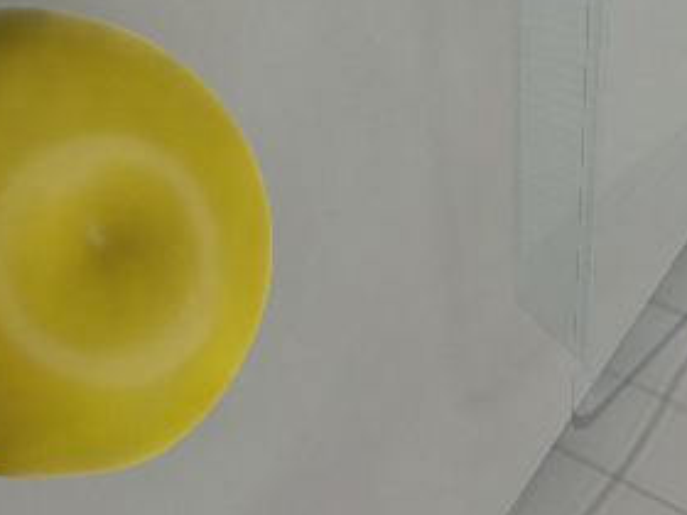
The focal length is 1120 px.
(1) Depth of the spot at (217,361) from the viewer? Round it.
Solution: 18 centimetres.
(2) What distance separates the spot at (312,82) from the spot at (217,361)? Round it.
Solution: 13 centimetres.
(3) Tell me if the spot at (312,82) is beyond 20 centimetres from the camera. Reply YES or NO.
Solution: YES.
(4) How far from the camera would you say the spot at (163,226) is? Round it.
Solution: 17 centimetres.
(5) Q: distance between the spot at (349,202) and the spot at (352,138)? Round it.
Solution: 2 centimetres.
(6) Can you tell how far the spot at (349,202) is from the camera? Round it.
Solution: 32 centimetres.
